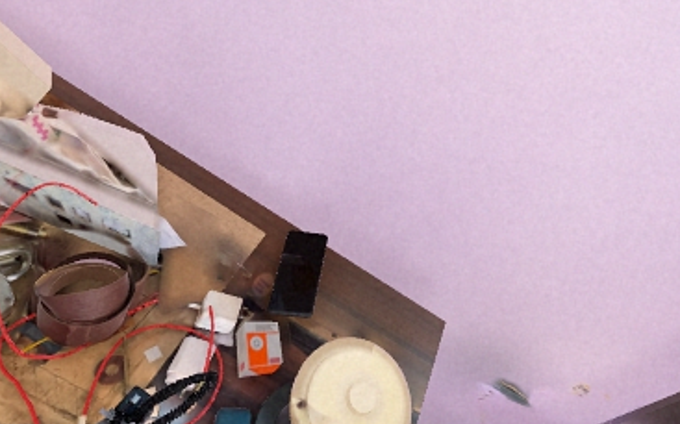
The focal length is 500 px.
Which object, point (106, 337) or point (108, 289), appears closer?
point (108, 289)

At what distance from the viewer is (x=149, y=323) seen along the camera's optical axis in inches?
35.39

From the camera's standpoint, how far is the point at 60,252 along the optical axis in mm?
907

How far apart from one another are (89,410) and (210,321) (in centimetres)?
17.8

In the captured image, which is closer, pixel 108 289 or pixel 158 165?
pixel 108 289

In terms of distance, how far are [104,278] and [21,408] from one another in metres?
0.183

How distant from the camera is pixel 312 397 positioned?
71.3cm

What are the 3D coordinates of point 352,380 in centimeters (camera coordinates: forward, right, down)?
(73.6, 3.1, 22.1)

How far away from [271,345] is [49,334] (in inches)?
11.73

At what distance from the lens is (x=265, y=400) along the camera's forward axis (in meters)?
0.892

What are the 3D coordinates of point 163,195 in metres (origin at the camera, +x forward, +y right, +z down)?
(1.020, -0.304, -0.045)

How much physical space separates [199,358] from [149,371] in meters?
0.067

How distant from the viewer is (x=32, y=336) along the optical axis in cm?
83.8

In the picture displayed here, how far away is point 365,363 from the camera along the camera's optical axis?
758 mm

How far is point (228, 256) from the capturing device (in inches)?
39.54

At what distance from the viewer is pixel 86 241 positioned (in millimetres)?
929

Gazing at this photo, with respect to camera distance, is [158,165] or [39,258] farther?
[158,165]

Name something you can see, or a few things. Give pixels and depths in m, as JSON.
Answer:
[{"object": "black phone", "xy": [306, 261], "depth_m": 0.999}, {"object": "cream round disc", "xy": [349, 397], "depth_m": 0.714}, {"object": "brown sandpaper roll", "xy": [88, 310], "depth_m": 0.789}]
